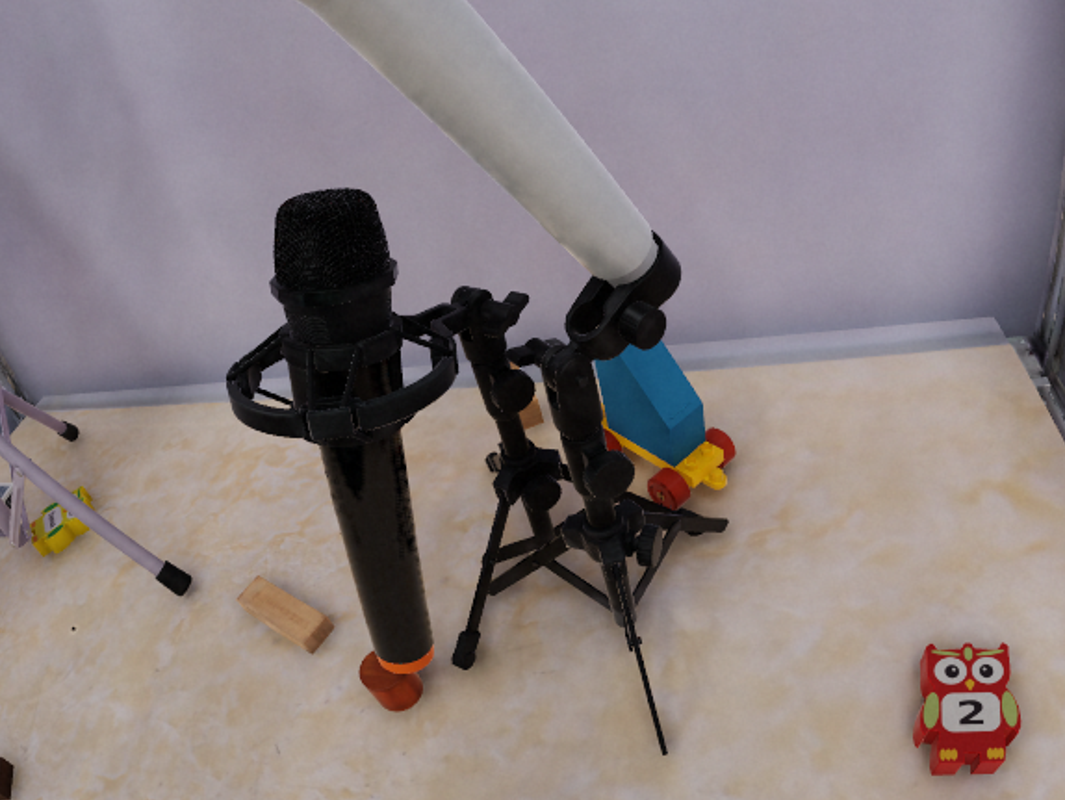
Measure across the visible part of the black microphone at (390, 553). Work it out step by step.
Actual span ~ 3.4 cm
Opposite edges: (348, 563), (419, 548)
Span in the image = sqrt((419 - 348)**2 + (563 - 548)**2) = 73 px
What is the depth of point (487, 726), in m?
0.36
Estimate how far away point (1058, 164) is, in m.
0.46
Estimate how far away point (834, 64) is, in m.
0.45
